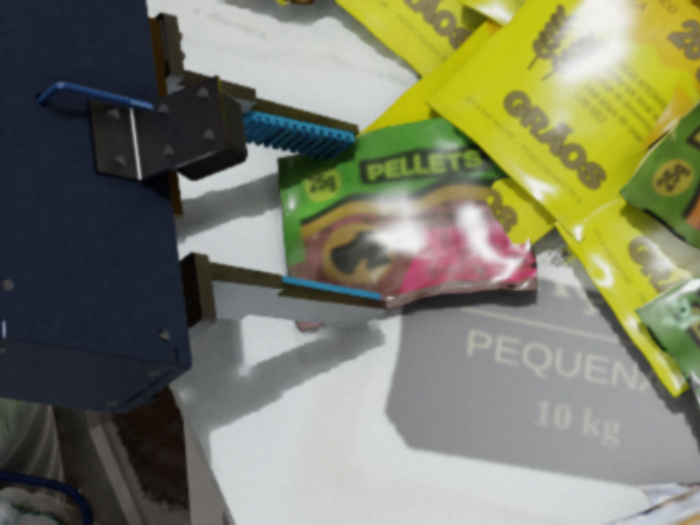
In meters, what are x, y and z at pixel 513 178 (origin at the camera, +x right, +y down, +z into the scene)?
(0.060, -0.031, 1.112)

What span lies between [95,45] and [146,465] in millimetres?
485

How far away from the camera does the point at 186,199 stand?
3.751 ft

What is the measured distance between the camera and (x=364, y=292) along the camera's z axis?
1095mm

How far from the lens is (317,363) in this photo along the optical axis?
1110mm

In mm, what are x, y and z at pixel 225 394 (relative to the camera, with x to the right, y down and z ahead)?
(-45, 48, 1109)

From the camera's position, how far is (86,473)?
5.689ft

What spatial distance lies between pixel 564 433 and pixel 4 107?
23.4cm

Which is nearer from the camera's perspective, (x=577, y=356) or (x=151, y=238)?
(x=151, y=238)

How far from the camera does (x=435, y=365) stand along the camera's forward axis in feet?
3.624

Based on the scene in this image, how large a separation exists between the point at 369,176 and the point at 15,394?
0.180 meters

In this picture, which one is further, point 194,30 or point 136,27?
point 194,30

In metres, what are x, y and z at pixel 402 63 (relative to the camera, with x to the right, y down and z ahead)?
(0.020, -0.075, 1.156)

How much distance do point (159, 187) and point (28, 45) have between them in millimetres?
65

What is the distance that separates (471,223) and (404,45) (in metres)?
0.082

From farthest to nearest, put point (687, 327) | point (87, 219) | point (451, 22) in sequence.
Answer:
1. point (451, 22)
2. point (687, 327)
3. point (87, 219)

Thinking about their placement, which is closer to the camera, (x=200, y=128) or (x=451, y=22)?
(x=200, y=128)

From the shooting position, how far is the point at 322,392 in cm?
110.5

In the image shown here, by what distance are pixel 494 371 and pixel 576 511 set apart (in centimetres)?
6.1

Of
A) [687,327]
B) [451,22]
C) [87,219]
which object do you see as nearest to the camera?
[87,219]

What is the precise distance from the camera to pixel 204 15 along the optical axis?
1.174m

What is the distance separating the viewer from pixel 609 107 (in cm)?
111.5

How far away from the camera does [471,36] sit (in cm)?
114.2
